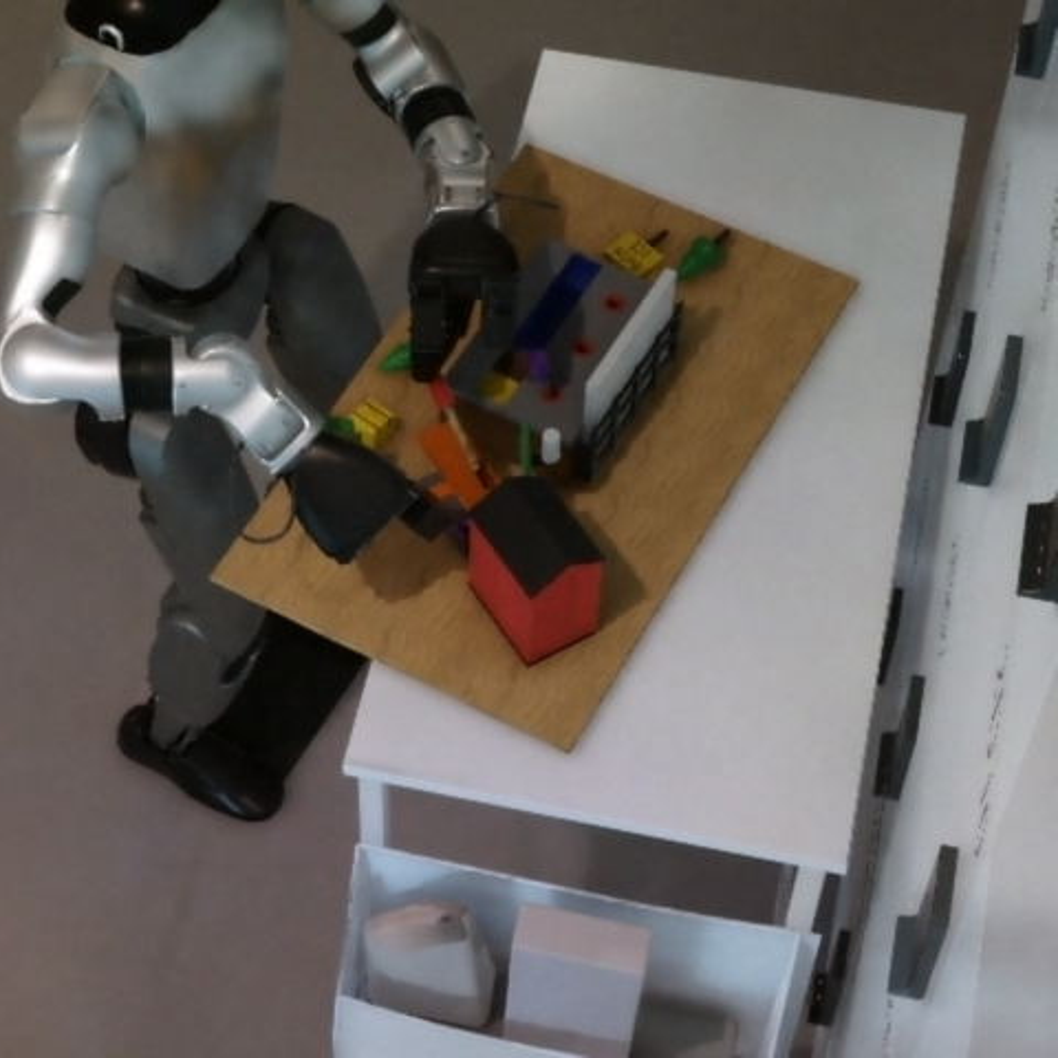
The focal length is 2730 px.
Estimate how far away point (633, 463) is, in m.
2.310
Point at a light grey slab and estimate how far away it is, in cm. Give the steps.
Pixel: (616, 378)
Edges: (584, 419), (676, 275)
Apparent span = sqrt((676 - 584)^2 + (419 - 275)^2) = 171 px
True span: about 14.8 cm
Depth = focal length * true span / apparent span = 2730 * 14.8 / 171 = 236.3 cm
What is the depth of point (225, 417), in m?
2.081
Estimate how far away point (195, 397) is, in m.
2.067
